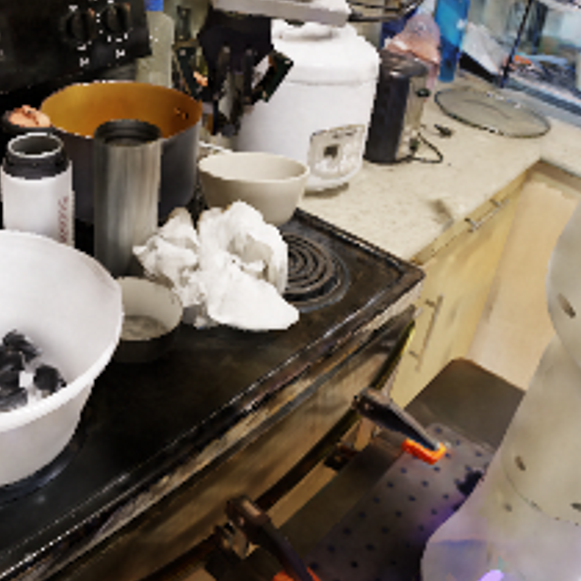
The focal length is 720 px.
How far away does the silver steel tumbler at (136, 189) sit from the point where this was shot? -> roughly 30.7 in
Does pixel (278, 134) lie farther from the camera than the crumpled white cloth at (195, 264)? Write 1 for yes and 0 for no. -> 1
Of pixel (148, 51) and pixel (305, 441), which is a longer way from the camera? -> pixel (148, 51)
Need depth of pixel (499, 532) from the camera. -> roughly 18.9 in
Camera distance of pixel (37, 136)? -> roughly 26.6 in
What's the camera's distance to pixel (493, 540)? -> roughly 19.0 in
How far away from the viewer does pixel (527, 37) sit? -> roughly 82.9 in
